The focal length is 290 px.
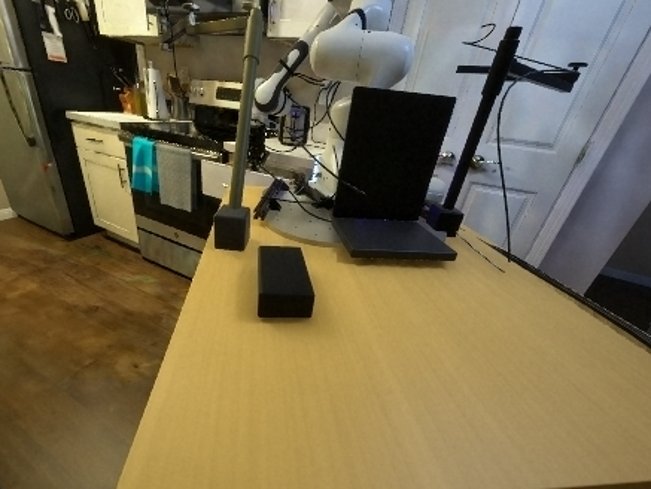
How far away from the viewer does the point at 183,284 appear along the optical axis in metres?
1.74

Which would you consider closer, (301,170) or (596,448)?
(596,448)

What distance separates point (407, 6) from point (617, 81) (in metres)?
0.93

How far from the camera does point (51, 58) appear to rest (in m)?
1.58

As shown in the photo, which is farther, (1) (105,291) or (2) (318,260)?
(1) (105,291)

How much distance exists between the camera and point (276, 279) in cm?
38.9

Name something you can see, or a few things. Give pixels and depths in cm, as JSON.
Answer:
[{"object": "grey towel", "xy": [183, 185], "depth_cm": 142.7}, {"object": "laptop", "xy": [392, 130], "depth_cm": 62.6}, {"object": "cabinet door", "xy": [118, 199], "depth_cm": 178.5}, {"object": "oven bottom drawer", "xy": [179, 258], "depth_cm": 174.0}, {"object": "black box", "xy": [286, 284], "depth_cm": 38.3}]

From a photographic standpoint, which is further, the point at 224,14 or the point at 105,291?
the point at 105,291

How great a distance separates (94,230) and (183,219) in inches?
44.88

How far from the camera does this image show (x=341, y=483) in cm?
22.0

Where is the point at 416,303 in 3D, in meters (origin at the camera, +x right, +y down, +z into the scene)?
(0.134, 0.095, 0.470)

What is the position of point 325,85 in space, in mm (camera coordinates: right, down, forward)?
(-18, -562, 1049)

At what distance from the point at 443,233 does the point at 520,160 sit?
1.07 m

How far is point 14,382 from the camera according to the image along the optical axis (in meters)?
0.97

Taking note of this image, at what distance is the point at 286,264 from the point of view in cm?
43.1

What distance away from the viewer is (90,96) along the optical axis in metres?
1.83

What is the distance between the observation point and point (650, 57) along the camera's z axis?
1.30 meters

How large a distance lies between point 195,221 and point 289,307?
1420 millimetres
